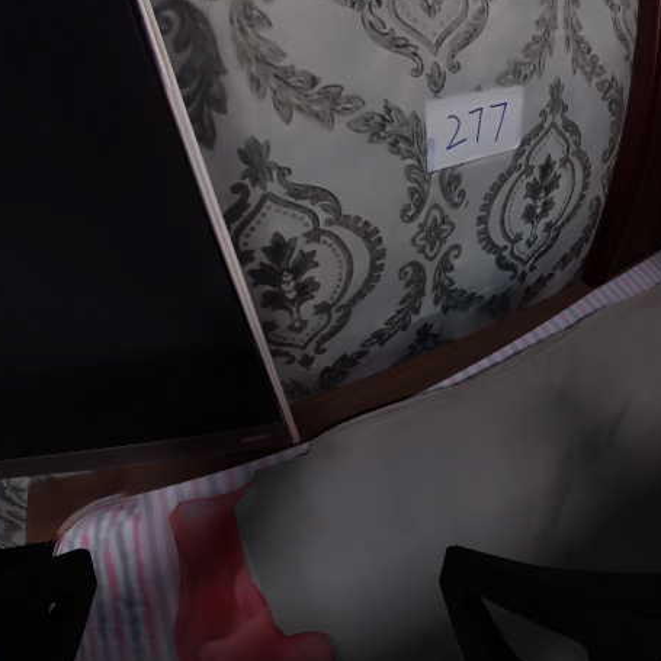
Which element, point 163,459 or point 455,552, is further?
point 163,459

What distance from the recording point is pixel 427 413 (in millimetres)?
526

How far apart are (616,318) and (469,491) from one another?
0.39 m

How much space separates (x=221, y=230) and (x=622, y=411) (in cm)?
58.1

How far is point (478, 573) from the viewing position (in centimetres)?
8.5

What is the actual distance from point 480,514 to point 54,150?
0.52 meters

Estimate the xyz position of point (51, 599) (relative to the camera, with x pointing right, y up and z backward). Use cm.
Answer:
(-5.8, -6.3, -6.2)

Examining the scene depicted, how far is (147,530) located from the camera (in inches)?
18.47

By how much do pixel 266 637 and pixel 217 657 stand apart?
64mm

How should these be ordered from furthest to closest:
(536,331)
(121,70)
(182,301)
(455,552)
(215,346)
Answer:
(536,331)
(215,346)
(182,301)
(121,70)
(455,552)

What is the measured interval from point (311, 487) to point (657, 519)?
1.533 ft

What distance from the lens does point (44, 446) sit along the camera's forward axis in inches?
12.96

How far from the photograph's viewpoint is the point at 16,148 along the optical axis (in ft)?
0.43

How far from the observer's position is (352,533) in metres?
0.44

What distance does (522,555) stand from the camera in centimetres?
39.2

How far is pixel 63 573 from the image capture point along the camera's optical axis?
70mm

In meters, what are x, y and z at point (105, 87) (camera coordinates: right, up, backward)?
(-0.090, 0.100, -0.128)

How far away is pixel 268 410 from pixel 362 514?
0.21 meters

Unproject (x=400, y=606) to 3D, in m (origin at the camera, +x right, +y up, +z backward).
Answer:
(0.089, -0.302, -0.377)

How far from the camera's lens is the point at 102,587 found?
0.41m

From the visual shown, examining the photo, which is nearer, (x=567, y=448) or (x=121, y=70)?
(x=121, y=70)

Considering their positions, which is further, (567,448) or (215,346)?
(567,448)

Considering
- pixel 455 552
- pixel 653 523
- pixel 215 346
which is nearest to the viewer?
pixel 455 552
